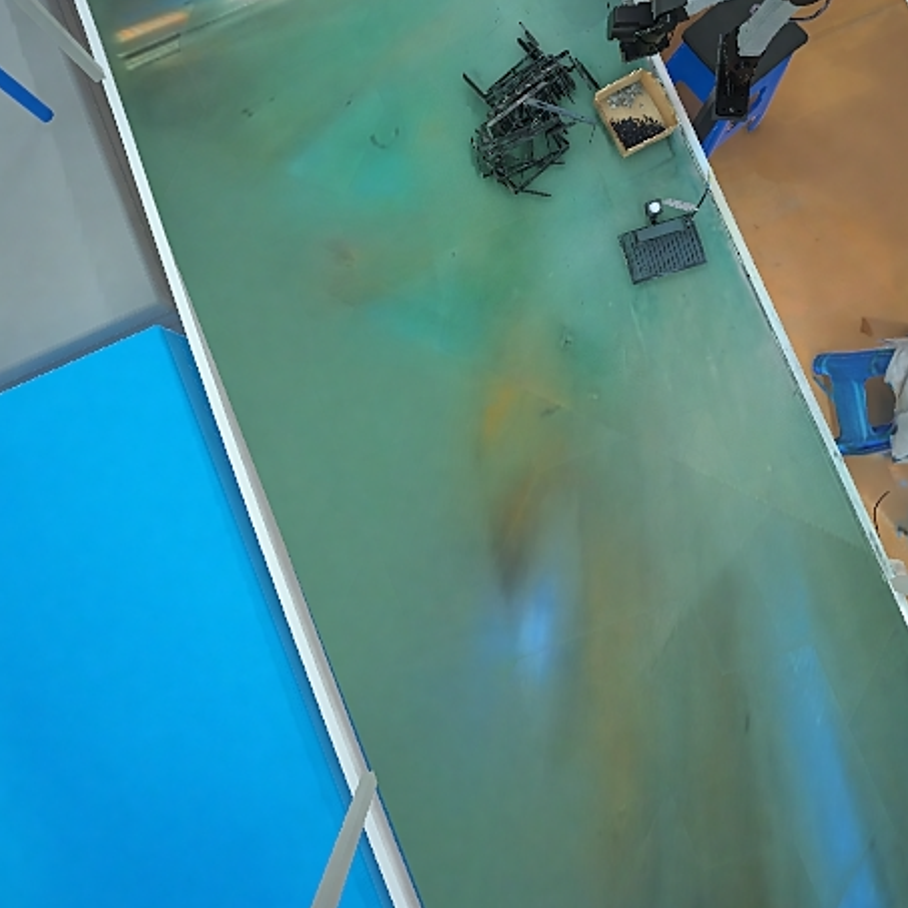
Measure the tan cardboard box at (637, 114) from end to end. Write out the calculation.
True size ≈ 17.6 cm
Edges: (619, 78), (651, 141)
Apparent size = √((651 − 619)² + (141 − 78)²) = 71 px
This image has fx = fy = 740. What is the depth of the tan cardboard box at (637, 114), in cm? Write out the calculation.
Depth = focal length × true size ÷ apparent size = 740 × 17.6 ÷ 71 = 183.4 cm
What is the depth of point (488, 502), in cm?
182.5
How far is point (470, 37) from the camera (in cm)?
187.8
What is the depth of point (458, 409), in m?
1.842
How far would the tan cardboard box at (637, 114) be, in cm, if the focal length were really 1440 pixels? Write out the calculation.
Depth = focal length × true size ÷ apparent size = 1440 × 17.6 ÷ 71 = 357.0 cm
